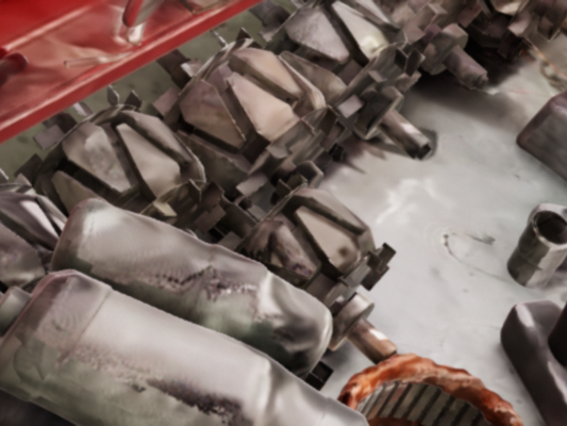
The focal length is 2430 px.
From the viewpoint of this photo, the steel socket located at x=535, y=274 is 1.4 m away.
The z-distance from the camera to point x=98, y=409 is 1.1 m.
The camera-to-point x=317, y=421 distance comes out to 1.1 m.
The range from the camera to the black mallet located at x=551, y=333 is 1.4 m.
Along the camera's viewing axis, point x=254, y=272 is 1.1 m out.
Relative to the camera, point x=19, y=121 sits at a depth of 1.2 m.
